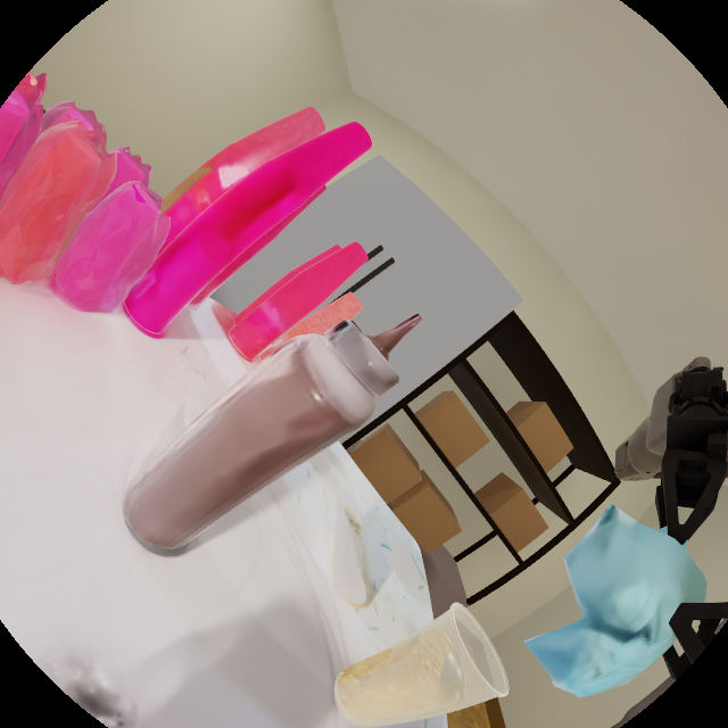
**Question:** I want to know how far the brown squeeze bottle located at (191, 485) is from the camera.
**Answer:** Close to 13.9 cm.

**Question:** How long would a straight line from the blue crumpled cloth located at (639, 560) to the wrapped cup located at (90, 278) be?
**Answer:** About 48.4 cm apart.

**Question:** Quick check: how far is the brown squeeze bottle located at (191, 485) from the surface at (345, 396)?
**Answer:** I'd say 9.9 cm.

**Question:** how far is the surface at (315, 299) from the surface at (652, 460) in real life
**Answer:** The distance is about 66.9 cm.

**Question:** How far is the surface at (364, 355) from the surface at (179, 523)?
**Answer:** That's roughly 14.9 cm.

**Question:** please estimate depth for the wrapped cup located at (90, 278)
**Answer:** I'd say 19.3 cm.

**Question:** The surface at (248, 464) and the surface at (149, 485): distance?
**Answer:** Just about 7.3 cm.

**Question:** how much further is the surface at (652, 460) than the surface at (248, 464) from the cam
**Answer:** Around 19.2 cm deeper.

